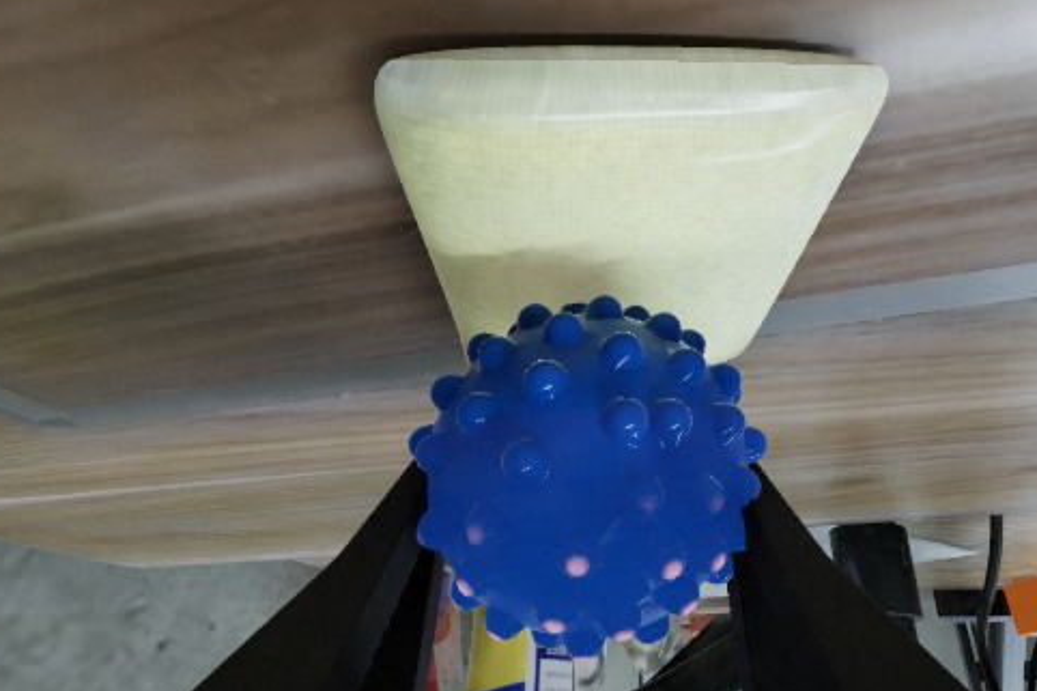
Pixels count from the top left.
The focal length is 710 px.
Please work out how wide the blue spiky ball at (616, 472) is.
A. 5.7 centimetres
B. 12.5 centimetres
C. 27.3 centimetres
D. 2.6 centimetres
A
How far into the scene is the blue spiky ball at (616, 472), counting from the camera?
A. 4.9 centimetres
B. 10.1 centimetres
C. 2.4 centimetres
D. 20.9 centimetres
B
